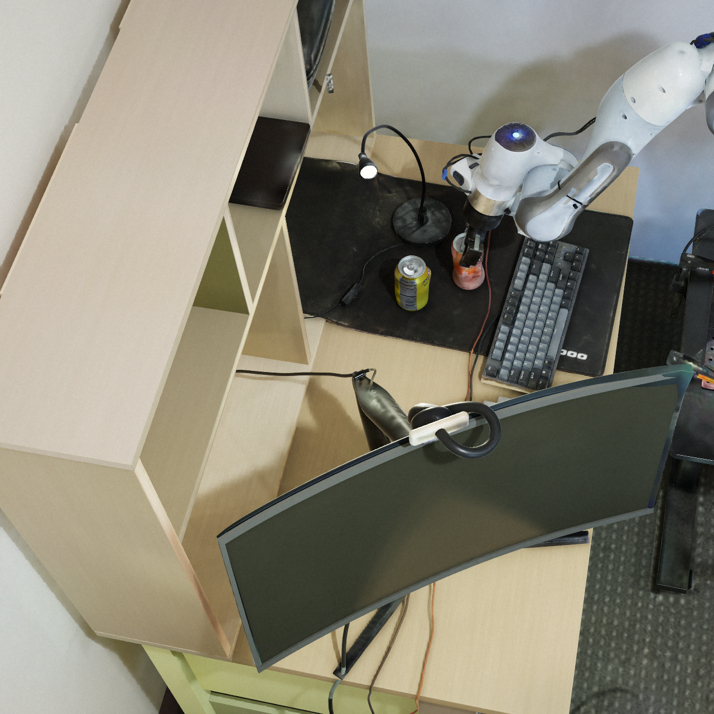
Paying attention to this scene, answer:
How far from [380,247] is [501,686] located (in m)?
0.946

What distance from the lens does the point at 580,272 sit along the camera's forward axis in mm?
2464

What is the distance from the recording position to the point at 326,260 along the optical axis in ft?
8.238

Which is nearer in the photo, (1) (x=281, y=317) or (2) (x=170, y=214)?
(2) (x=170, y=214)

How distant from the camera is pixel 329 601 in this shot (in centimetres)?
190.3

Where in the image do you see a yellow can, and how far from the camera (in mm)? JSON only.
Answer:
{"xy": [410, 267], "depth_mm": 2374}

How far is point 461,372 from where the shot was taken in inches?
93.73

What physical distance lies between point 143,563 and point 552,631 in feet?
2.443

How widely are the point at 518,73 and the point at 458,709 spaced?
155.2cm

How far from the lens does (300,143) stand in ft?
6.727

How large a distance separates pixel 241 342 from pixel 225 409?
503 mm

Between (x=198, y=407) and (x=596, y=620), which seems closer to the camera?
(x=198, y=407)

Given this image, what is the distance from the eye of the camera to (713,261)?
2474mm

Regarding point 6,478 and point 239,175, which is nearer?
point 6,478

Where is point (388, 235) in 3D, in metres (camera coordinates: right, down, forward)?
(0.066, -0.256, 2.564)

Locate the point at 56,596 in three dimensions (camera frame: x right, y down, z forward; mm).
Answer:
(-502, 400, 2038)

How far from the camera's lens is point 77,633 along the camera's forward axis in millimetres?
2161

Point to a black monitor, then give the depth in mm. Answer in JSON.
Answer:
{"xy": [506, 464], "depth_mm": 1828}

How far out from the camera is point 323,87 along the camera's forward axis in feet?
7.037

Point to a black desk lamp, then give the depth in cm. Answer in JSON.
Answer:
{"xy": [421, 225], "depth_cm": 254.6}
